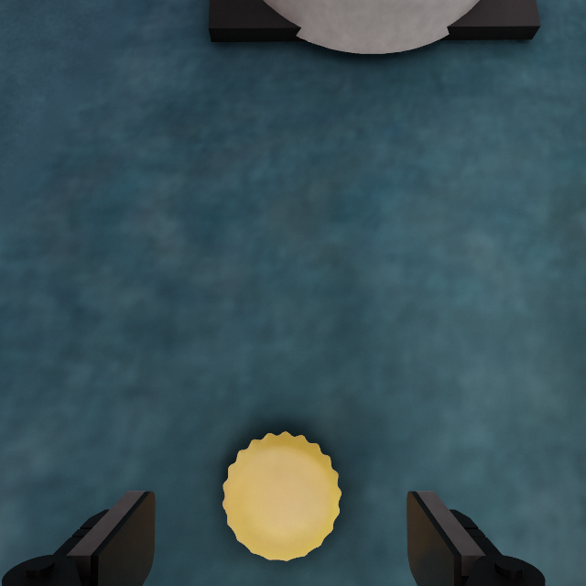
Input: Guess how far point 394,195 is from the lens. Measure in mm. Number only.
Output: 218
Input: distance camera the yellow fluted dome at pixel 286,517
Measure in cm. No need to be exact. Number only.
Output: 16
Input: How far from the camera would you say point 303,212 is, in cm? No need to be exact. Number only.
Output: 22
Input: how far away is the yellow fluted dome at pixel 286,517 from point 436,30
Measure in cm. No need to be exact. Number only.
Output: 24
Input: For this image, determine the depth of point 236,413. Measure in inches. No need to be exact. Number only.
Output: 8
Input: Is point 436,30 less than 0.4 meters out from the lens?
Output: Yes.
